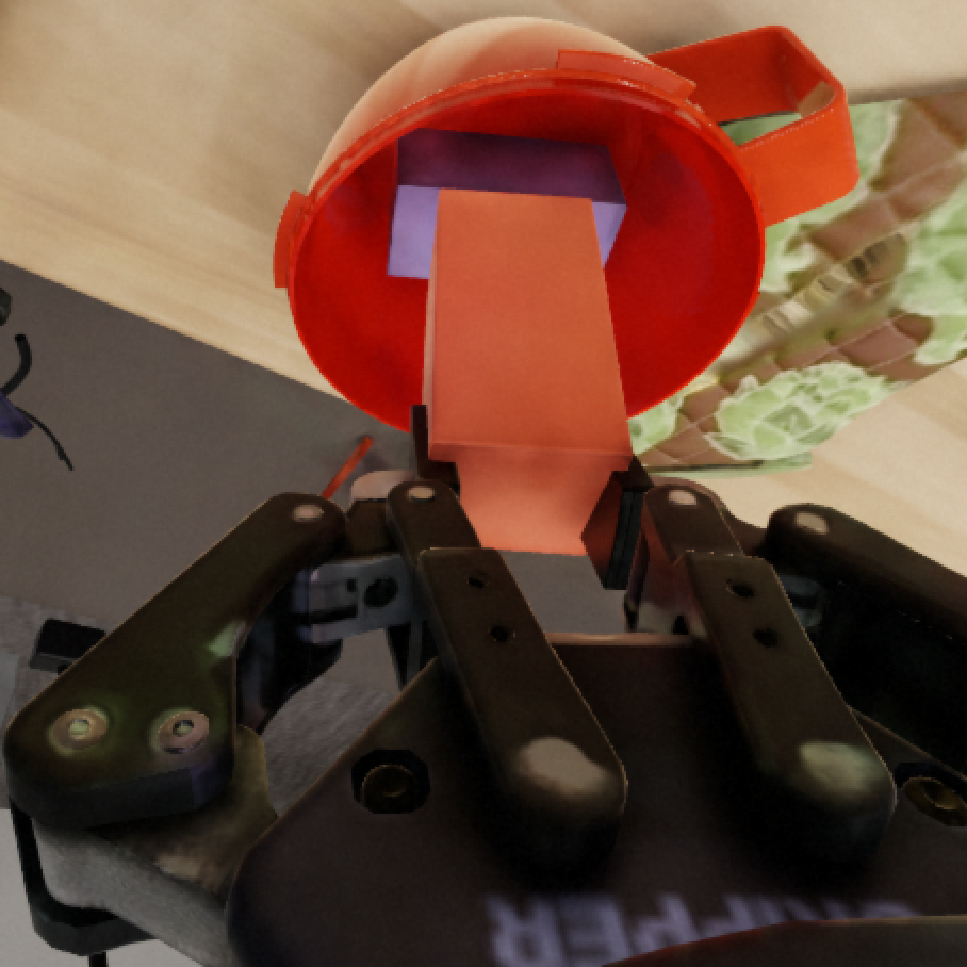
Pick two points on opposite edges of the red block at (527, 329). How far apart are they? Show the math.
Actual size ≈ 8.3 cm
Edge pixels: (527, 194), (527, 551)
Size in the image = 551 - 194 = 357 px
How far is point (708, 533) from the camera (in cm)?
11.6
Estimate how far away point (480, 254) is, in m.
0.171
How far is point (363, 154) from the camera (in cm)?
19.2
